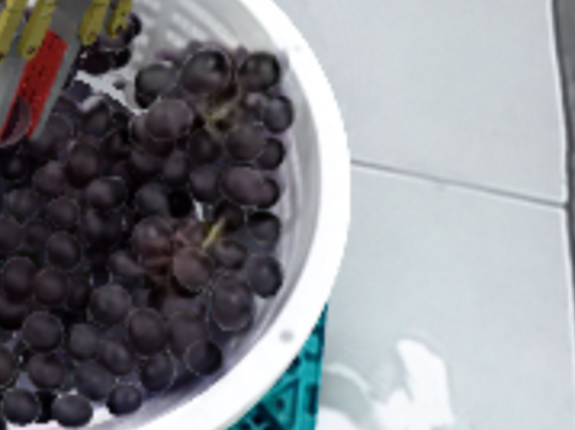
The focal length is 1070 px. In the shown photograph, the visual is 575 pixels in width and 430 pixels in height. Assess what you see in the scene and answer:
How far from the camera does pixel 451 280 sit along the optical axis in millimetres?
1523

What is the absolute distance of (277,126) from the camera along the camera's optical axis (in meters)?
0.68

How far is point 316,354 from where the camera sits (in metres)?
0.93

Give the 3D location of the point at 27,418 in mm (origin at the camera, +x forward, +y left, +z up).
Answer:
(590, 146, -116)

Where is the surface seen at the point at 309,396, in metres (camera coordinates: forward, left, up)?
(0.905, -0.017, -0.150)

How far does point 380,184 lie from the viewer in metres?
1.58

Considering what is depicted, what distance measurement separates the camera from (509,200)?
1623 millimetres

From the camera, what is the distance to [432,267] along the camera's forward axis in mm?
1527

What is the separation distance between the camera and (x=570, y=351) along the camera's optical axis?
1.51 metres

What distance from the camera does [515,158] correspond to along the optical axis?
1668 millimetres

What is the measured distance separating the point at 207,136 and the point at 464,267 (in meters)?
0.91

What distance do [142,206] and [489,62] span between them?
46.08 inches

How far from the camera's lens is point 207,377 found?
628mm

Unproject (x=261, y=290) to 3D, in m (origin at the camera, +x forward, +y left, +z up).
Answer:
(0.667, 0.016, -0.047)
